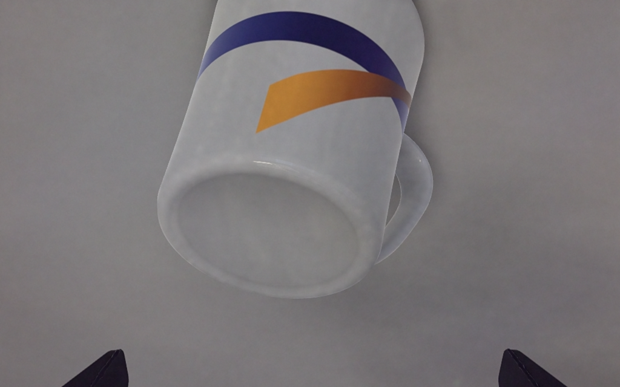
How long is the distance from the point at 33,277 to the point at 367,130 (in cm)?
33.8

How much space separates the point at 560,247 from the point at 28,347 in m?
0.442

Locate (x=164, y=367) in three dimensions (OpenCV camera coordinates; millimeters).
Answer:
(-122, 146, 509)

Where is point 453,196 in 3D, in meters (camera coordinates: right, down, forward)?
(0.070, 0.001, 0.296)

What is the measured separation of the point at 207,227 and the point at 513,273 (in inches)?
8.35

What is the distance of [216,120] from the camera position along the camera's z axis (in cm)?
16.7

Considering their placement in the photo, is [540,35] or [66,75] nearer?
[540,35]

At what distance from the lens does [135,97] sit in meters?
0.281

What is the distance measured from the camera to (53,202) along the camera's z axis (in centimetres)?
35.5

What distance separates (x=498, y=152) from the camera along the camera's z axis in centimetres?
27.0

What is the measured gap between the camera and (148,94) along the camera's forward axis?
10.94 inches

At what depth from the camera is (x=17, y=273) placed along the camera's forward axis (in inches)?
16.79

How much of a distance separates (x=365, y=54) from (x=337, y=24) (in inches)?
0.51

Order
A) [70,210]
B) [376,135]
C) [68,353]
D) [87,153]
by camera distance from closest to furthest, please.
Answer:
1. [376,135]
2. [87,153]
3. [70,210]
4. [68,353]

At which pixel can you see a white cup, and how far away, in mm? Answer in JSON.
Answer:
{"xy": [287, 77], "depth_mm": 172}

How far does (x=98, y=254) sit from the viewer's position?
0.390 metres

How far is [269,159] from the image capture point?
15.4 cm

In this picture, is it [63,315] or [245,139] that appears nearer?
[245,139]
